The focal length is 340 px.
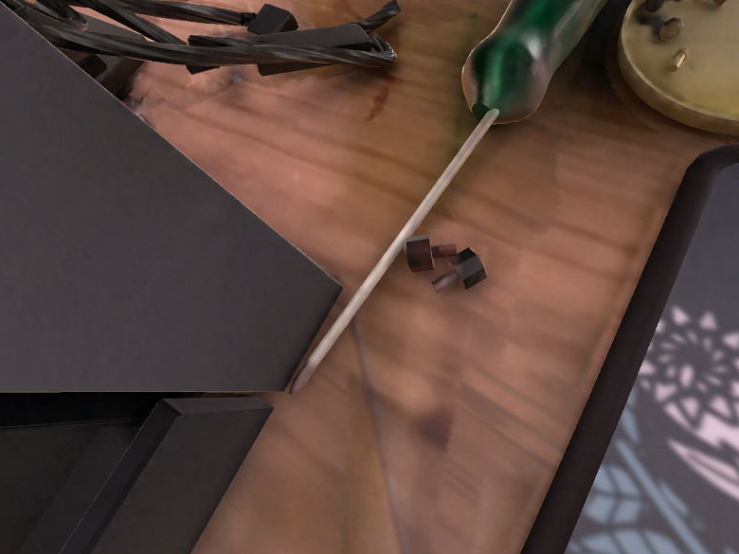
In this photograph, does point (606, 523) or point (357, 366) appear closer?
point (606, 523)

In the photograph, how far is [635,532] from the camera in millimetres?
64

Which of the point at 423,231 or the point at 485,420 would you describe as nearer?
the point at 485,420

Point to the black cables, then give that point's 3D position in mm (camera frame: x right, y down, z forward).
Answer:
[224, 16], at (-60, -112, 152)

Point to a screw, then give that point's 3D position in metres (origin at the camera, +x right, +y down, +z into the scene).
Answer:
(418, 259), at (0.014, -0.005, 0.092)

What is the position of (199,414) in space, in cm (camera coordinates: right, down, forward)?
(-3.5, 2.9, 7.4)

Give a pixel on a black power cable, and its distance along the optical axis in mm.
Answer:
[263, 44], 116 mm

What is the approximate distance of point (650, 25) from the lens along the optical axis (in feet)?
0.33

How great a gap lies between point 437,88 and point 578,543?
0.455 feet

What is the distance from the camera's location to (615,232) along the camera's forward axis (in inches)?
3.41

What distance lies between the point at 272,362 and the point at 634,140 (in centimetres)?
12.3

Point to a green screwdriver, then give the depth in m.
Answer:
(538, 30), 0.092 m

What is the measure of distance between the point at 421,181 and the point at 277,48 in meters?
0.06

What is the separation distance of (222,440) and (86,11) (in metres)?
0.26

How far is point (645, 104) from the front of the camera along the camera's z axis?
9.6 centimetres

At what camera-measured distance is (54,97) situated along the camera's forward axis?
0.04 metres

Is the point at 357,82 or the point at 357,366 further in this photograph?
the point at 357,82

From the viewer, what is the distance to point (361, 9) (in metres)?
0.15

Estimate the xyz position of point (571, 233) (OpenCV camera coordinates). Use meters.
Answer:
(0.059, -0.013, 0.090)

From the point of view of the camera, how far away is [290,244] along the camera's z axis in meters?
0.08

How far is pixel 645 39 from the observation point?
100mm
